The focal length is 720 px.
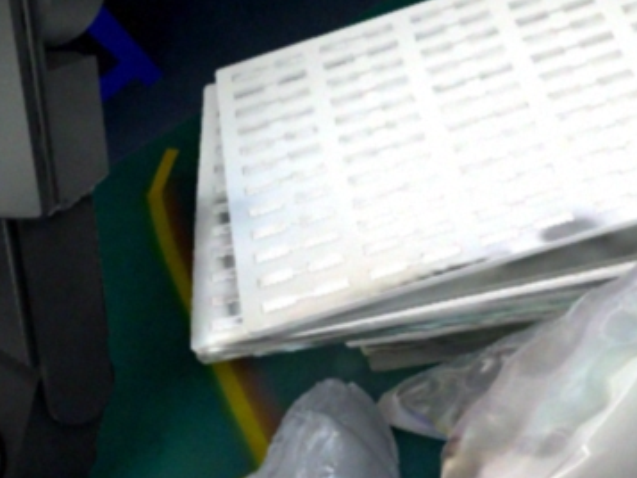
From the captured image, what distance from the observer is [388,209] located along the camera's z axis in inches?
19.80

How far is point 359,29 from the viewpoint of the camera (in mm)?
599

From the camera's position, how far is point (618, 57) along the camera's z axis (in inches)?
20.23

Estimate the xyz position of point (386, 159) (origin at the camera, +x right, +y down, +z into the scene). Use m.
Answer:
(0.050, -0.058, 0.525)

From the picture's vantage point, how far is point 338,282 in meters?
0.491

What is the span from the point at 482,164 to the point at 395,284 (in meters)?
0.111

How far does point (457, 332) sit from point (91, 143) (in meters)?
0.297

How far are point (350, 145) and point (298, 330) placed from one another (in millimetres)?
146

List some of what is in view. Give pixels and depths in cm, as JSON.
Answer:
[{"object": "big whitish bag", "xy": [628, 387], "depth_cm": 32.3}, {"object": "flat rectangular slab", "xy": [377, 361], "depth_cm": 57.5}]

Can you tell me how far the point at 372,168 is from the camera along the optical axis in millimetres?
525

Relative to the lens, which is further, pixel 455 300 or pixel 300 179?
pixel 300 179

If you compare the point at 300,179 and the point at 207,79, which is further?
the point at 207,79

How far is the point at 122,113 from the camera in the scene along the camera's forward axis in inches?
75.89

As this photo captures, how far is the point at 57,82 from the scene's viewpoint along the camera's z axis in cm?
40.1

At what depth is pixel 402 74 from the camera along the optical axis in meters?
0.562

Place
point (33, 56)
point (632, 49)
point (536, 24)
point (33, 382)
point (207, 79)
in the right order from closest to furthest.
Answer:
point (33, 56) < point (33, 382) < point (632, 49) < point (536, 24) < point (207, 79)

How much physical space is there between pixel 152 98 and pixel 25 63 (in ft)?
5.241

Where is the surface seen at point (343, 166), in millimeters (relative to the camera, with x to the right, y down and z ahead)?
(19, -53, 533)
